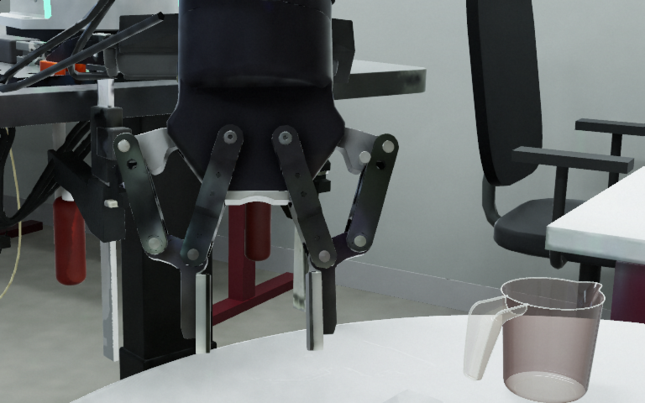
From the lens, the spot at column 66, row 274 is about 0.855 m away.
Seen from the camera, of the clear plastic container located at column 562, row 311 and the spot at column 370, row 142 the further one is the clear plastic container located at column 562, row 311.
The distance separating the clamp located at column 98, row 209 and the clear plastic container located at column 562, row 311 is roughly 0.375 m.
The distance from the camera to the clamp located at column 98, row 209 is 0.794 m.
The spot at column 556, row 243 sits 1.336 m from the camera.
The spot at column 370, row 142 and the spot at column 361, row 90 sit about 0.518 m from each other.
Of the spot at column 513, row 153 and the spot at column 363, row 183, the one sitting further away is the spot at column 513, row 153.
